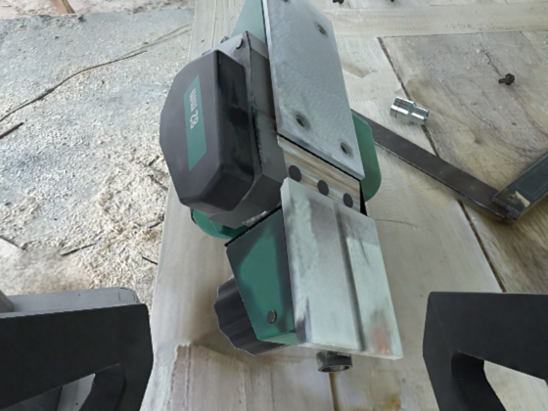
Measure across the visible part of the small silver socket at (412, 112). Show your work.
Real size ≈ 4.2 cm
Endpoints: (391, 105), (427, 118)
Size in the image = √((427 − 391)² + (118 − 105)²) = 38 px
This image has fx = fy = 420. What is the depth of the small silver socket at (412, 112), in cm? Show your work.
Depth = focal length × real size / size in the image = 420 × 4.2 / 38 = 46.4 cm
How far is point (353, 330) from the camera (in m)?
0.203
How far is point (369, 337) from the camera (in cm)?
21.0
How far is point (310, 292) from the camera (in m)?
0.192
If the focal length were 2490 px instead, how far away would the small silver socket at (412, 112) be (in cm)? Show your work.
Depth = focal length × real size / size in the image = 2490 × 4.2 / 38 = 275.2 cm
